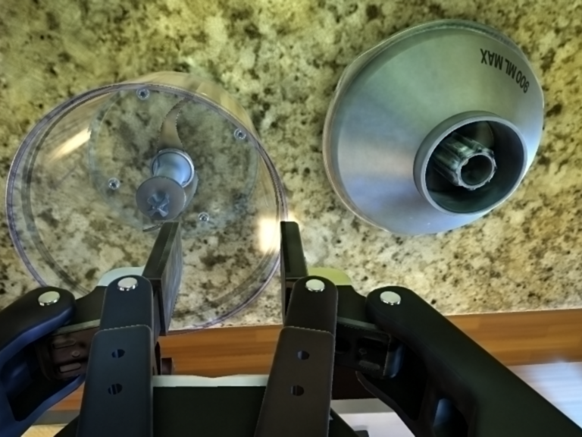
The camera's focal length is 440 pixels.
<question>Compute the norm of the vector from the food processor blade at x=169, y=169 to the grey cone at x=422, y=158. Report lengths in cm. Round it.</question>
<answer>14 centimetres</answer>
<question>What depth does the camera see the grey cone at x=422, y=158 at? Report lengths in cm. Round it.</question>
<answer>23 centimetres</answer>
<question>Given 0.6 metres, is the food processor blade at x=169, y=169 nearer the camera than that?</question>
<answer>yes</answer>
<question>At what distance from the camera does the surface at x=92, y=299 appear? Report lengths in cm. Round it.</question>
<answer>11 centimetres</answer>
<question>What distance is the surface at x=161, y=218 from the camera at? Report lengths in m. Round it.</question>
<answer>0.24 metres</answer>
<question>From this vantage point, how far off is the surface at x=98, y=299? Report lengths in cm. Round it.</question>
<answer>11 centimetres</answer>
